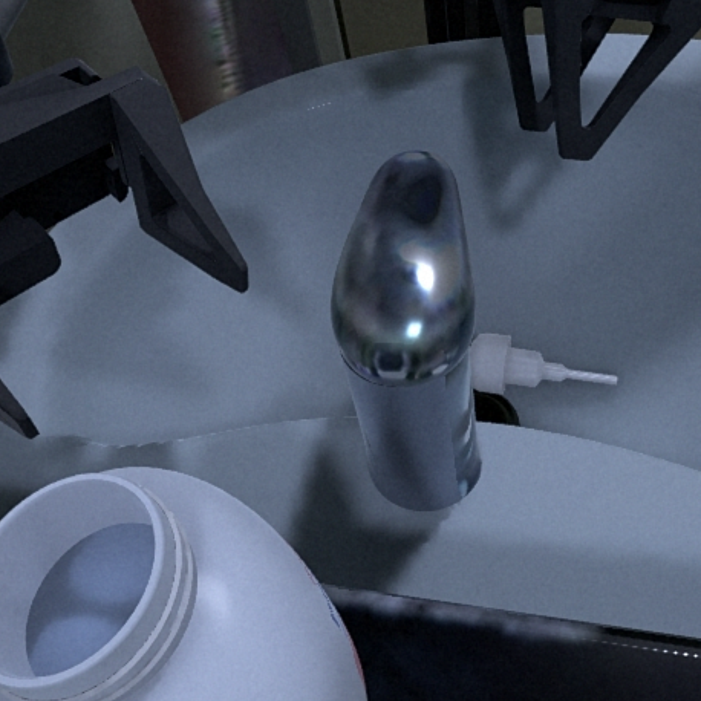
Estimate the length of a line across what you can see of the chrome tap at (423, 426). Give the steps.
Physical size ≈ 4.5 cm
Edges: (362, 434), (475, 420)
Size in the image = √((475 - 362)² + (434 - 420)²) = 114 px
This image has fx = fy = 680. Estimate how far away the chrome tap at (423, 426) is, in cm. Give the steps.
Distance = focal length · physical size / size in the image = 680 · 4.5 / 114 = 26.8 cm
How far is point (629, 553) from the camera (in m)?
0.27
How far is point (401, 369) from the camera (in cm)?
21.7
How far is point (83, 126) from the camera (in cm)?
24.1
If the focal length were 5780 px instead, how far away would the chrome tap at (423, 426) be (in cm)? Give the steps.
Distance = focal length · physical size / size in the image = 5780 · 4.5 / 114 = 228.2 cm
